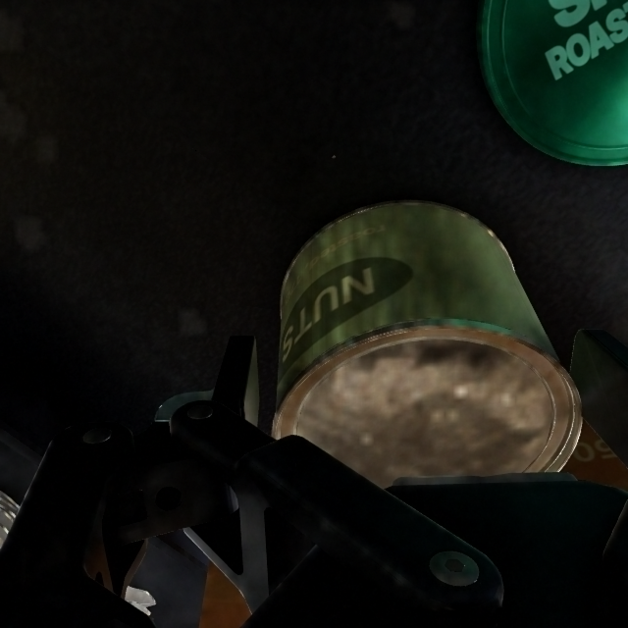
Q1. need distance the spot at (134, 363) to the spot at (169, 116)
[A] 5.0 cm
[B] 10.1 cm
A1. [B] 10.1 cm

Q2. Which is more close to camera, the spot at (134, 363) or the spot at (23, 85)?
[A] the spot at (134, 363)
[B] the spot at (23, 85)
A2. [B] the spot at (23, 85)

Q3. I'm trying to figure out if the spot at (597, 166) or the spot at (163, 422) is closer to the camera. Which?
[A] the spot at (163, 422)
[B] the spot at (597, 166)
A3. [A] the spot at (163, 422)

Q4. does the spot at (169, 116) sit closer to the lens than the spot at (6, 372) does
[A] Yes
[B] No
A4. [A] Yes

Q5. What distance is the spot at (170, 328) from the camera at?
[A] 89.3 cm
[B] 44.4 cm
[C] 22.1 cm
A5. [C] 22.1 cm

